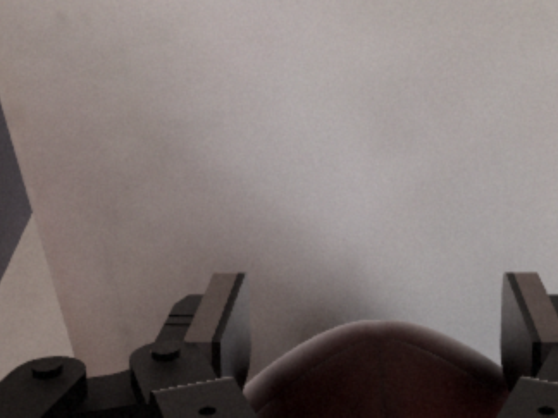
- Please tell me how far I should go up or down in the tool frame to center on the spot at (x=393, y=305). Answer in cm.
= down 2.3
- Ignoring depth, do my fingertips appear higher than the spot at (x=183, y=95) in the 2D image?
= no
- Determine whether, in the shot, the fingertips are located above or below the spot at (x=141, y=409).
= above
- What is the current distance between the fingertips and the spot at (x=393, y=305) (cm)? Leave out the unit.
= 6.6
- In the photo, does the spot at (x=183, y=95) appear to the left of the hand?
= yes
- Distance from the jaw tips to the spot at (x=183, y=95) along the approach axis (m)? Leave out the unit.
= 0.039
